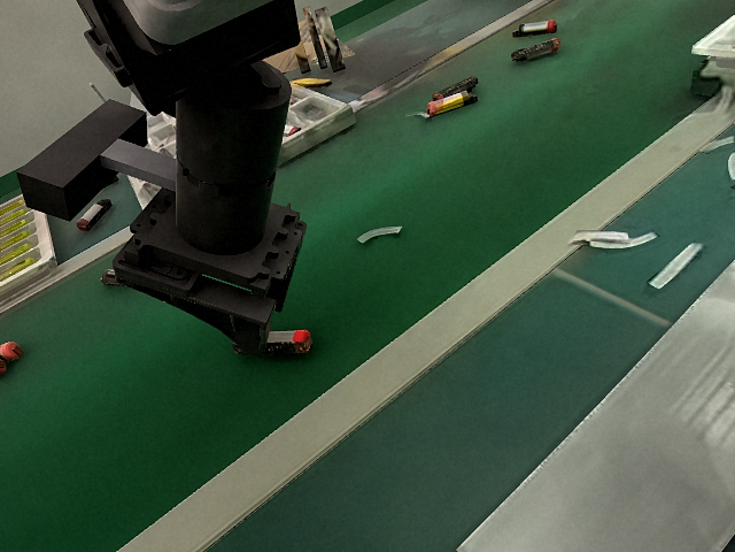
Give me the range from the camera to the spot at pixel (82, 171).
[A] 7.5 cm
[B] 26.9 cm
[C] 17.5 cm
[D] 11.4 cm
[B]
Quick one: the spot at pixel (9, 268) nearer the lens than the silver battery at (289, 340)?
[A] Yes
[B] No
[B]
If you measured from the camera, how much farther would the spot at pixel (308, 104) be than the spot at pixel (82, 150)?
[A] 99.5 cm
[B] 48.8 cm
[B]
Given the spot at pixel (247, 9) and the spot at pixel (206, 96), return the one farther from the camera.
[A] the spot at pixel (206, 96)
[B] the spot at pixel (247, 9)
[A]
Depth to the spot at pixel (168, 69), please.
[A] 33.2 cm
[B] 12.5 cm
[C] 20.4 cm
[C]
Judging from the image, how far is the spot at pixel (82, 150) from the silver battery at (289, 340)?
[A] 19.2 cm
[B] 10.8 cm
[A]
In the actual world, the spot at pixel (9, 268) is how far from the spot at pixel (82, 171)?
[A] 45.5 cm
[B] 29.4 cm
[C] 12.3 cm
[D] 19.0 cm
[A]
